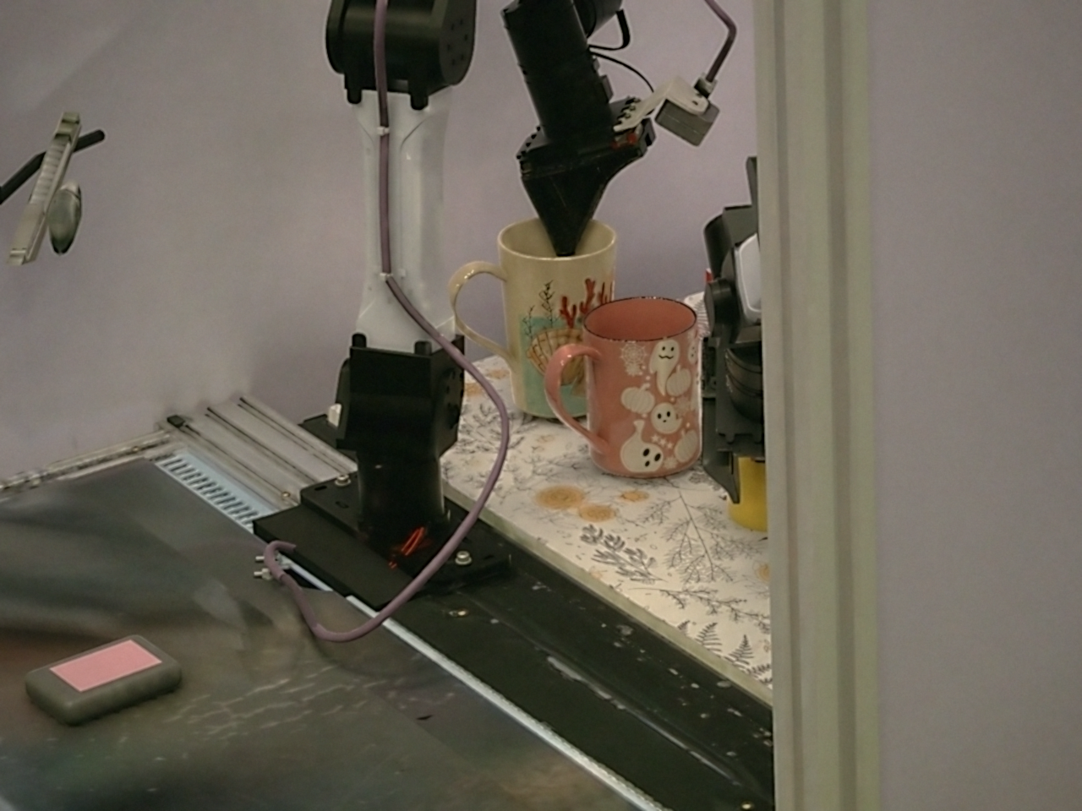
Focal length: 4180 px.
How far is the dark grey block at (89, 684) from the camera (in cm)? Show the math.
Actual size ≈ 9.8 cm
Opposite edges: (37, 703), (169, 656)
Size in pixels = √((169 - 37)² + (703 - 656)²) = 140 px
Distance = focal length · actual size / size in pixels = 4180 · 9.8 / 140 = 292.6 cm
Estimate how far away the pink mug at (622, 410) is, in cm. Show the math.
Actual size ≈ 14.0 cm
Opposite edges: (619, 299), (625, 478)
Size in pixels = √((625 - 619)² + (478 - 299)²) = 179 px
Distance = focal length · actual size / size in pixels = 4180 · 14.0 / 179 = 326.9 cm
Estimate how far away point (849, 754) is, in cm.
214.0
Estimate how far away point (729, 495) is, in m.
3.08
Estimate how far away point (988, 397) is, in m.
2.11
